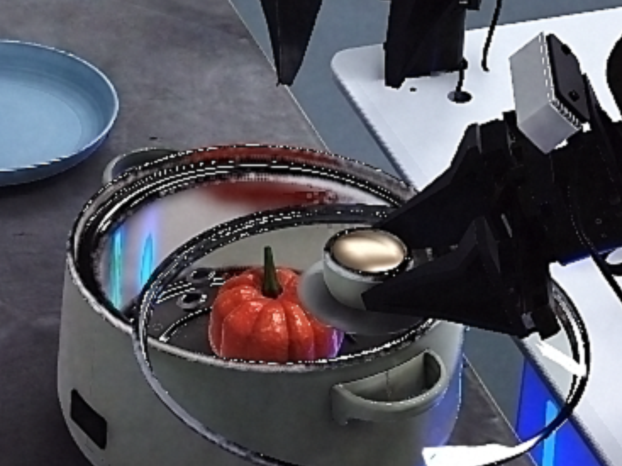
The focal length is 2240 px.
The distance between the lens and the blue plate near (36, 126) is 170 centimeters.
How much farther the point at (349, 72) is than the point at (531, 183) from the camera: 71 centimeters.
The point at (572, 233) is at a depth of 110 centimeters.
Measured from the camera, the point at (102, 368) is 129 centimeters away.
From the lens, the point at (287, 197) is about 144 centimeters away.
Comparing the point at (51, 436) with the point at (597, 246), the nearer to the camera is the point at (597, 246).
